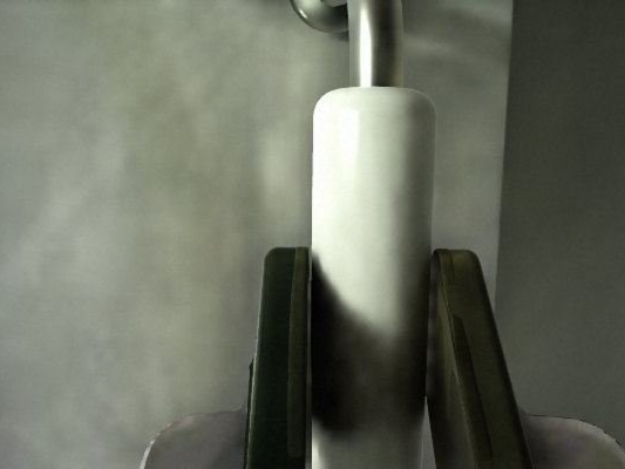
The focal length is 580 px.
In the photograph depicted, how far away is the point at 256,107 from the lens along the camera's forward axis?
0.103 metres

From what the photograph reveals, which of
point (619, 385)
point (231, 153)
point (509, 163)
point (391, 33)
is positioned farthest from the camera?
point (619, 385)

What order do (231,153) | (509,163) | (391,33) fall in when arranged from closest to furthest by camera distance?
1. (391,33)
2. (231,153)
3. (509,163)

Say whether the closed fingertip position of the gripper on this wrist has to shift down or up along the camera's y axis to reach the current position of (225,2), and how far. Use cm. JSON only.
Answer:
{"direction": "up", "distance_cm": 4.9}

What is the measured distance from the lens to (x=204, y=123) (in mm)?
101

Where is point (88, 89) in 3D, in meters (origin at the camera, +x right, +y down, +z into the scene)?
(-0.036, -0.023, 0.094)

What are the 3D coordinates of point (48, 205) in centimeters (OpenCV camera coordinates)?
(-4.3, -0.5, 9.5)

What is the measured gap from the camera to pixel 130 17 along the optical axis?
3.73 inches

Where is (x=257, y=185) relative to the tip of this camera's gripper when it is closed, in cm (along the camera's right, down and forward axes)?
(-1.9, -1.8, 1.1)

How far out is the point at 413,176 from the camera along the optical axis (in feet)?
0.263

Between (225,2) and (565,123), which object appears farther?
(565,123)

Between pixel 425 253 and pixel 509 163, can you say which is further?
pixel 509 163

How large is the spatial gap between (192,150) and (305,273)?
0.110ft

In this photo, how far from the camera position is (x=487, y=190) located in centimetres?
12.0

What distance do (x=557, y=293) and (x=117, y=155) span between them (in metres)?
0.159

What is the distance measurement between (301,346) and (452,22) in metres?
0.074

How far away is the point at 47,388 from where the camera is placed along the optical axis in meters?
0.099

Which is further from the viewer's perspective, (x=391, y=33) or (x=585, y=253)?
(x=585, y=253)

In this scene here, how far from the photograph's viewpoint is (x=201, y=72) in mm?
99

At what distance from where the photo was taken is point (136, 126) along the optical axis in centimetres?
9.7

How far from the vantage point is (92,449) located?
4.03 inches

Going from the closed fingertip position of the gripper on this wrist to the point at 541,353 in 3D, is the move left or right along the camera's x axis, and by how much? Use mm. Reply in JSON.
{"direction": "right", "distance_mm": 71}

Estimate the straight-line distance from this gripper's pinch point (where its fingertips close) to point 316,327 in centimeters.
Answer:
1.2

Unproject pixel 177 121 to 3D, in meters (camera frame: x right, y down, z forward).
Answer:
(-0.023, -0.019, 0.099)

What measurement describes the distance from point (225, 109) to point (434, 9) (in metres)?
0.045
